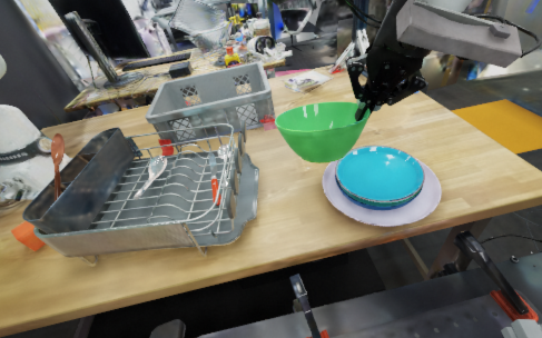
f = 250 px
the cutlery caddy at (77, 207) z-depth = 51.3 centimetres
farther from lens, the grey dish rack at (178, 215) or the grey storage bin at (256, 106) = the grey storage bin
the spot at pixel (120, 145) distance from lens = 66.3 centimetres
depth reading for the spot at pixel (267, 83) = 81.0 centimetres
estimated depth of the spot at pixel (335, 109) = 47.9 centimetres
which farther the spot at pixel (109, 205) vs the spot at pixel (412, 77) = the spot at pixel (109, 205)
the spot at pixel (154, 108) z-depth = 82.3 centimetres
